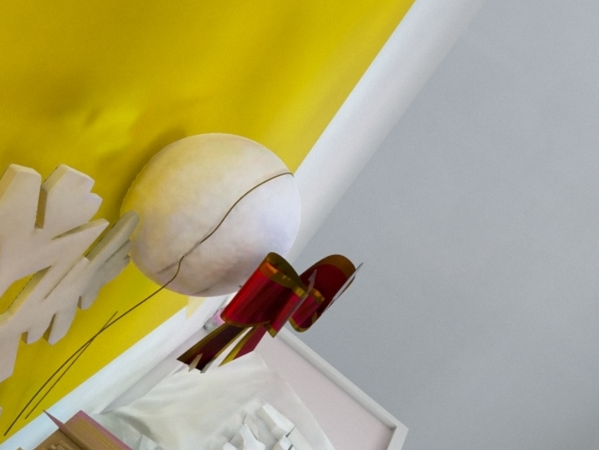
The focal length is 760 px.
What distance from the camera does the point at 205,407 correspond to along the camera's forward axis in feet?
3.092

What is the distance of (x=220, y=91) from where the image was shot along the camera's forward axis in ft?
1.638

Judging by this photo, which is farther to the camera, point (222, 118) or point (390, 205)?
point (390, 205)

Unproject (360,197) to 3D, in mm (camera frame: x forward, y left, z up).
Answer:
(1915, -154, 68)

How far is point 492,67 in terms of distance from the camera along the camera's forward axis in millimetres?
1764

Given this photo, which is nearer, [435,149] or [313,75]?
[313,75]

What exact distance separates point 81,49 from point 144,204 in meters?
0.149

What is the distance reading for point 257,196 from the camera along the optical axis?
0.429m

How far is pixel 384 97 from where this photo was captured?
1.298 m

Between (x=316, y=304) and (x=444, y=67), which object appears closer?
(x=316, y=304)

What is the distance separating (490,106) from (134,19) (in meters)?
1.553

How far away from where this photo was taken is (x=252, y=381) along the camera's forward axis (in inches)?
40.27

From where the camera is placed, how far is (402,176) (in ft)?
6.144

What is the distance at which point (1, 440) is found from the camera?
2.016ft

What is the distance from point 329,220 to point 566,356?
2.199 ft

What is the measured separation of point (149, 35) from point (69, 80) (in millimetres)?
53

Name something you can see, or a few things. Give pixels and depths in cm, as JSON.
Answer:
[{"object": "white crate", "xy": [399, 436], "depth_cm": 133.3}, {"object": "white snowflake", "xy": [36, 316], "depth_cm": 39.0}, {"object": "wooden stick", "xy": [64, 445], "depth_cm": 42.3}, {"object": "red bow", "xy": [272, 306], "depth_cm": 42.5}]

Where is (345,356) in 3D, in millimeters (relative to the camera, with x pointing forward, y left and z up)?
(2005, -121, -348)
